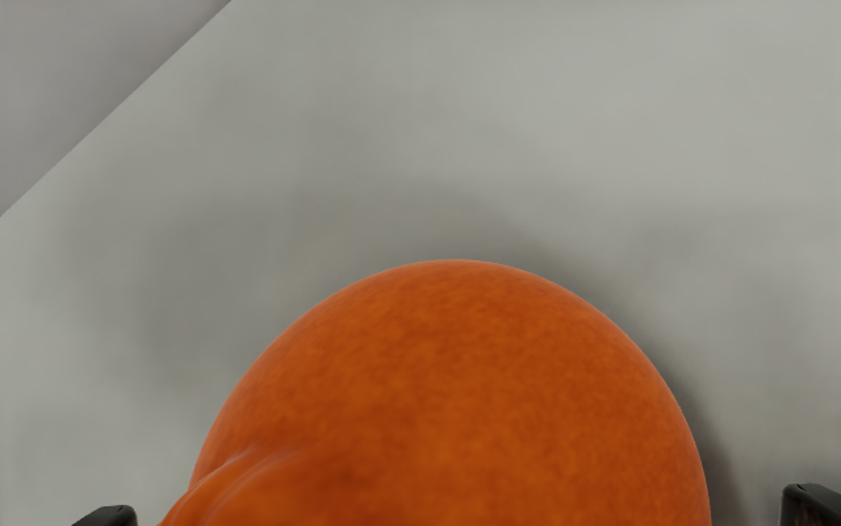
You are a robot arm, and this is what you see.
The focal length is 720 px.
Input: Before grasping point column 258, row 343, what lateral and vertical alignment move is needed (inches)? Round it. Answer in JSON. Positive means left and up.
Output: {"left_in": 2, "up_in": 0}
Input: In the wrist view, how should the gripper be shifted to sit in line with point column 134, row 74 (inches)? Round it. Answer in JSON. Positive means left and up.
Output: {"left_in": 4, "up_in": 3}
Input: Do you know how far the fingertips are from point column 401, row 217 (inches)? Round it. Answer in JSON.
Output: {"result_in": 3}
